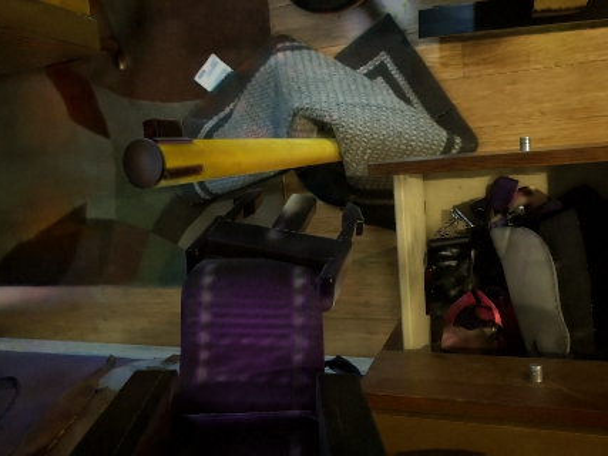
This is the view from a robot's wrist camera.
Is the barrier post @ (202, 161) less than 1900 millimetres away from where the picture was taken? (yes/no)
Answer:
yes
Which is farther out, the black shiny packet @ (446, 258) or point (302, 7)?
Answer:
point (302, 7)
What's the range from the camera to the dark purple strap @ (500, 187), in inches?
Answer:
around 30.4 inches
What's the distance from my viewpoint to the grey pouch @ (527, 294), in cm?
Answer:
around 71.4 centimetres
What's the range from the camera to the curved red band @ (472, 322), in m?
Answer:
around 0.755 metres
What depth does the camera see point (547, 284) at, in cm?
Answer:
around 70.5 centimetres
